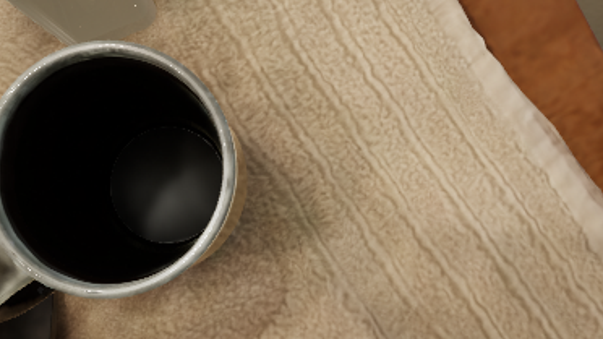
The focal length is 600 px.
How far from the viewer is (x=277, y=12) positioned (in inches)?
10.15

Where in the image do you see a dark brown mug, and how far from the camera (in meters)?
(130,200), 0.247 meters

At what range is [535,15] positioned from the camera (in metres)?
0.27

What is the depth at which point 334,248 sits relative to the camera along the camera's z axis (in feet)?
0.82

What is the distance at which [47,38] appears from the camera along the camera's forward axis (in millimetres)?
254

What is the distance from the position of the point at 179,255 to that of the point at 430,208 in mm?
106

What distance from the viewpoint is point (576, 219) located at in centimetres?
25.4

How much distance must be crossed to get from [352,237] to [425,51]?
0.09 metres

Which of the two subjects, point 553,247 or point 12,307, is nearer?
point 12,307

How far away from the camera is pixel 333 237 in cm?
25.0

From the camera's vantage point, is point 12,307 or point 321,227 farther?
point 321,227

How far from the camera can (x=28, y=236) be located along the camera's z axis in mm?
177

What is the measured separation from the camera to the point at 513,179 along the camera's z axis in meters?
0.25

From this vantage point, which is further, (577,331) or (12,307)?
(577,331)

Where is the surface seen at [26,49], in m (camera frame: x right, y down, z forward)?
(-0.116, -0.051, 0.249)

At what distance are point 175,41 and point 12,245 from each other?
0.12 m

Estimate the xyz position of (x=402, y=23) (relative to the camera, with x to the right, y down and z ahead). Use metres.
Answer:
(0.043, -0.062, 0.259)

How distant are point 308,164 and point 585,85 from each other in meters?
0.12
